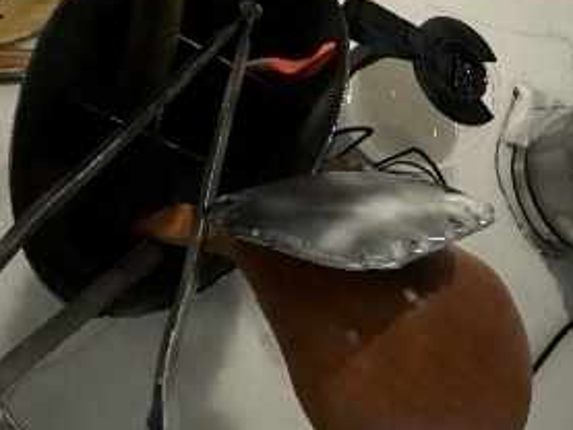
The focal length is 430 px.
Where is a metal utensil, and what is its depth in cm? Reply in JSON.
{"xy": [354, 213], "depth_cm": 10.7}
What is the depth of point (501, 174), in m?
0.460
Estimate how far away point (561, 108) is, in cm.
49.8
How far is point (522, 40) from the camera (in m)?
0.544
